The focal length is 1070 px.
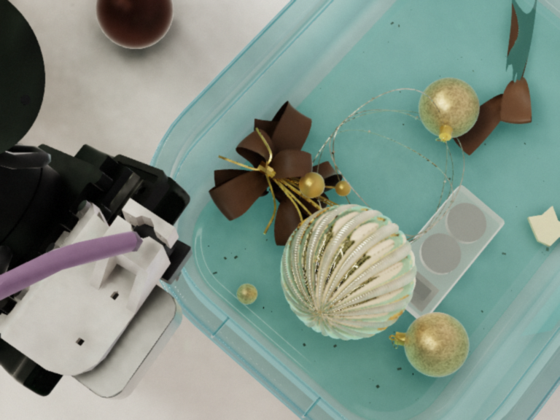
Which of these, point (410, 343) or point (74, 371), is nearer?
point (74, 371)

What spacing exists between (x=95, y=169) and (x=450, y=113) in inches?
12.05

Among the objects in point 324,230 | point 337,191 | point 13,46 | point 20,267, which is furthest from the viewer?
point 337,191

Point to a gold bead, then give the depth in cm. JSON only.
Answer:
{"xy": [243, 294], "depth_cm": 64.6}

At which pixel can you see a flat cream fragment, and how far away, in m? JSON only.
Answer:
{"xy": [545, 227], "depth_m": 0.696}

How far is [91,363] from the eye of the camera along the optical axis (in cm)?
36.5

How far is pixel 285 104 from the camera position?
2.227 feet

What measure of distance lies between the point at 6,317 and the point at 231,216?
0.242m

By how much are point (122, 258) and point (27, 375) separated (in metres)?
0.086

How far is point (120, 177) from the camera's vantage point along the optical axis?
0.424 meters

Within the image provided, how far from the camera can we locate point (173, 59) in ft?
2.286

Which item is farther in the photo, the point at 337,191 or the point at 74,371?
the point at 337,191

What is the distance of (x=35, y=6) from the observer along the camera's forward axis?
693mm

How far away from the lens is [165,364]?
2.111ft

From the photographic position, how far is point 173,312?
1.224ft

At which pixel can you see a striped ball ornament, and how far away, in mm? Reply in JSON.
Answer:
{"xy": [364, 297], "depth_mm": 594}

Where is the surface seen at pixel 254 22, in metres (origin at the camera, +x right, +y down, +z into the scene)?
(-0.017, -0.124, 0.712)

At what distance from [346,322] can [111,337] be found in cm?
25.3

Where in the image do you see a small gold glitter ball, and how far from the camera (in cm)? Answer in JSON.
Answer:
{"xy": [435, 352], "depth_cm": 62.9}

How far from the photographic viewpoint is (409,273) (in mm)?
612

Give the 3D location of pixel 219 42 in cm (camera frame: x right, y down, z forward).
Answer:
(-3.9, -11.0, 70.5)
